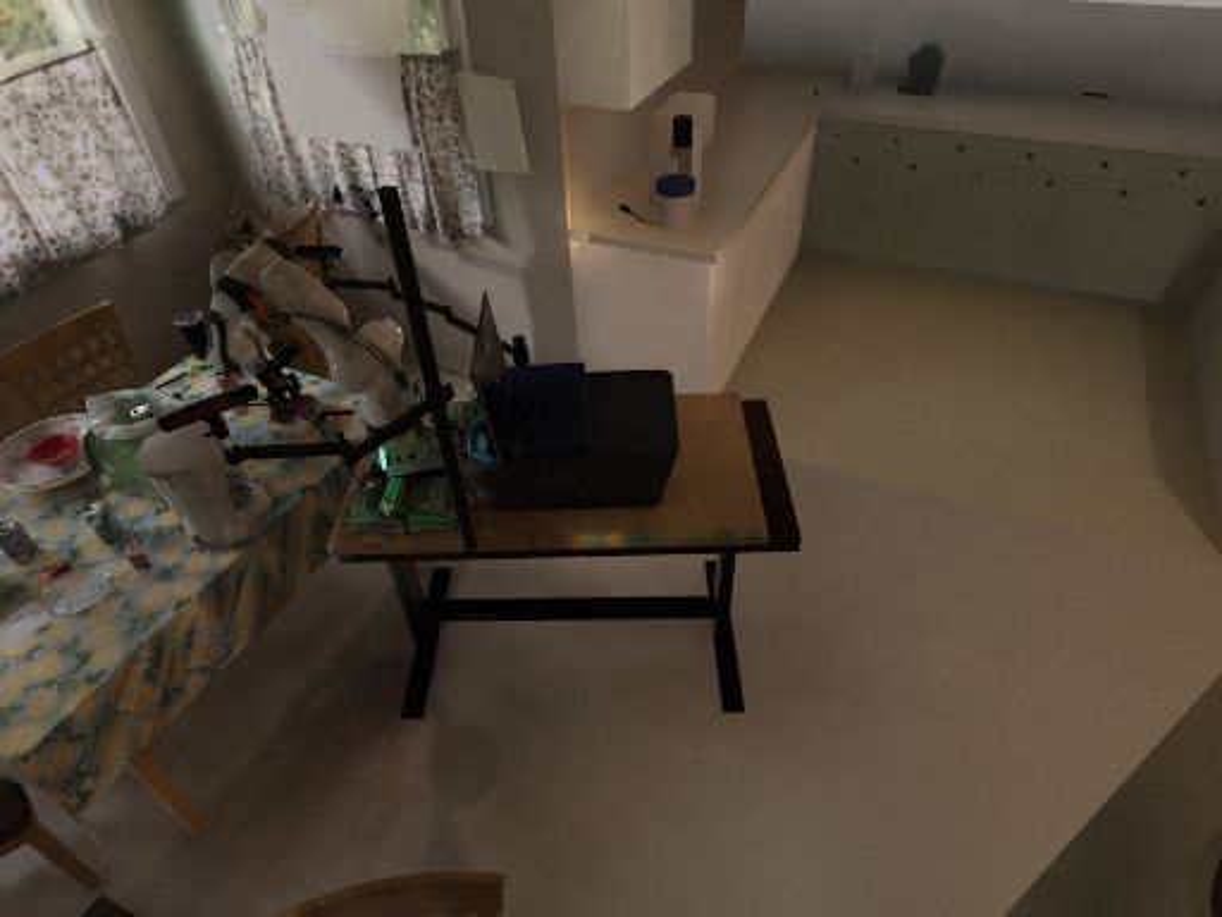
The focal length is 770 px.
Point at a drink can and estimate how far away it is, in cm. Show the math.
Position in the image: (108, 528)
Opposite edges: (90, 503), (119, 543)
Apparent size = √((119 - 90)² + (543 - 503)²) = 49 px
Real size ≈ 13.0 cm
Distance = focal length × real size / apparent size = 770 × 13.0 / 49 = 204.3 cm
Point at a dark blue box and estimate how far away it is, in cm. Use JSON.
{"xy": [554, 426], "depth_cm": 193.2}
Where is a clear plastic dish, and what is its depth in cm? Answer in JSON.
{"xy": [87, 579], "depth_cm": 200.5}
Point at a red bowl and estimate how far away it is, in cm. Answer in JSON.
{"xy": [48, 450], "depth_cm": 236.1}
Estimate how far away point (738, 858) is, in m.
2.155
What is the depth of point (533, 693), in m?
2.563
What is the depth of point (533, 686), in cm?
258.3
